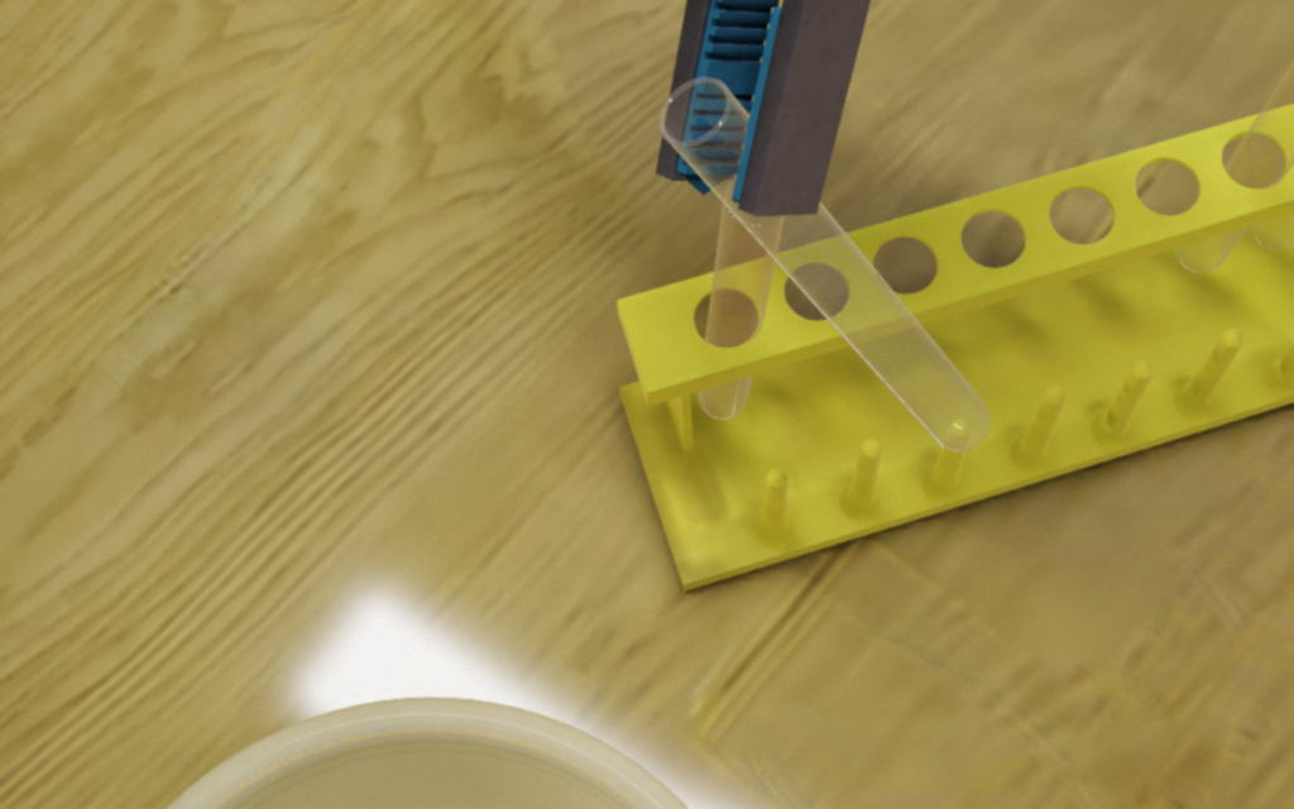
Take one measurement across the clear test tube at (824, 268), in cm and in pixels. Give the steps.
Physical size ~ 1.8 cm
Edge pixels: (801, 290), (854, 243)
Apparent size = sqrt((854 - 801)**2 + (290 - 243)**2) = 71 px
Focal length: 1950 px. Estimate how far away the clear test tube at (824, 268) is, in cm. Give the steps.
Depth = focal length * physical size / apparent size = 1950 * 1.8 / 71 = 49.4 cm
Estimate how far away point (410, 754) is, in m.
0.638
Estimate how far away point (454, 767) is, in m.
0.648
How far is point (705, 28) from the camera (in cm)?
46.4
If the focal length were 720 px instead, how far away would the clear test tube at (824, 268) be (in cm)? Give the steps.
Depth = focal length * physical size / apparent size = 720 * 1.8 / 71 = 18.3 cm
